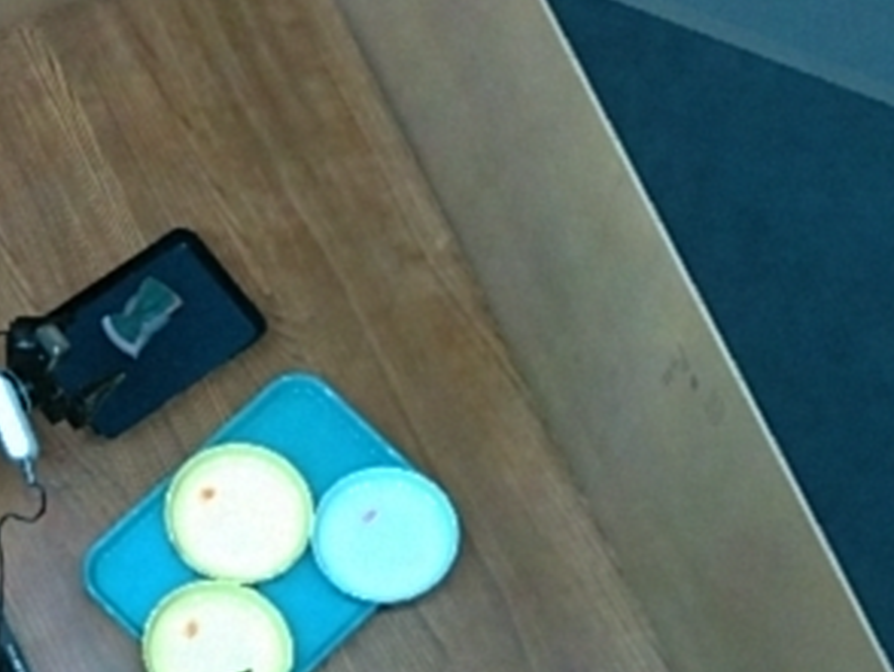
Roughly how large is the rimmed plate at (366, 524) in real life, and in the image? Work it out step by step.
Real size ≈ 18.4 cm
Edges: (310, 535), (456, 535)
Apparent size = 456 − 310 = 146 px
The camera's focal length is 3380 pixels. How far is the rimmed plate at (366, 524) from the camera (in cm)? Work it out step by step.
Distance = focal length × real size ÷ apparent size = 3380 × 18.4 ÷ 146 = 426.0 cm
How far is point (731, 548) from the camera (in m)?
3.932
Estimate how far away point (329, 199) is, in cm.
443.5
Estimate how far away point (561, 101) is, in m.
3.840
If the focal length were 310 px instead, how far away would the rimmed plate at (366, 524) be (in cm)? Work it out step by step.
Distance = focal length × real size ÷ apparent size = 310 × 18.4 ÷ 146 = 39.1 cm
